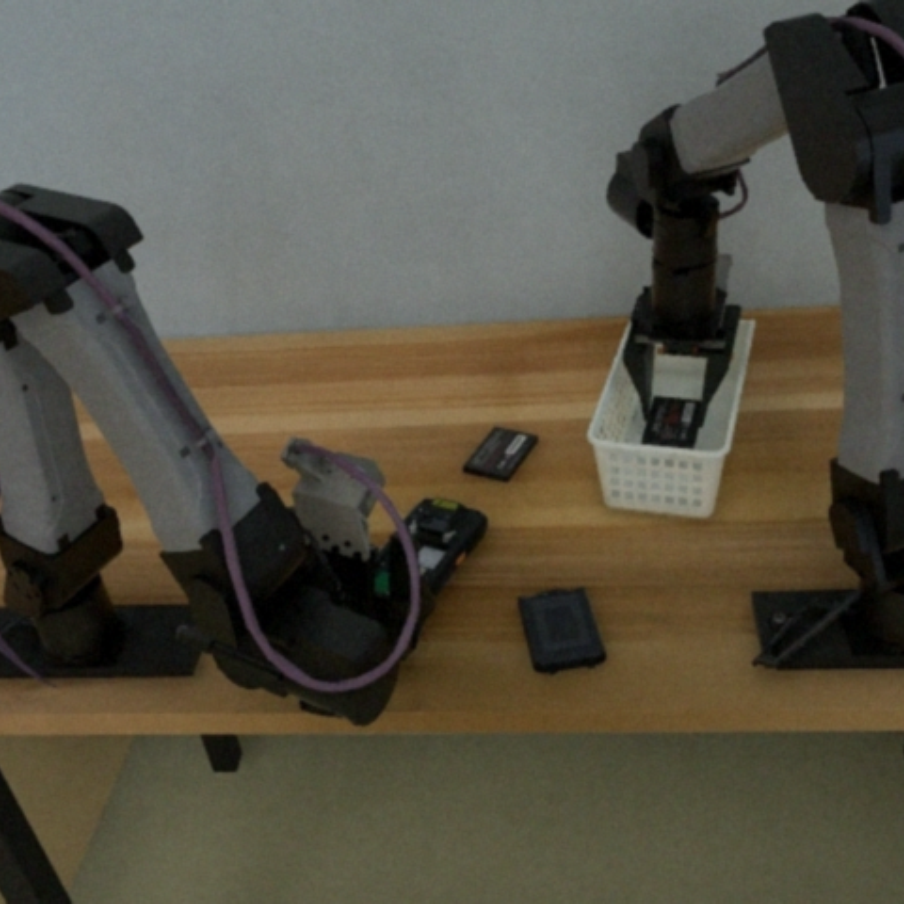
The estimated width of the black back cover located at (x=552, y=622) is 5.9 centimeters.
From the lens, the black battery located at (x=511, y=445) is about 110.2 centimeters away.
The black battery located at (x=511, y=445) lies at a distance from the black back cover located at (x=552, y=622) of about 25.3 centimeters.
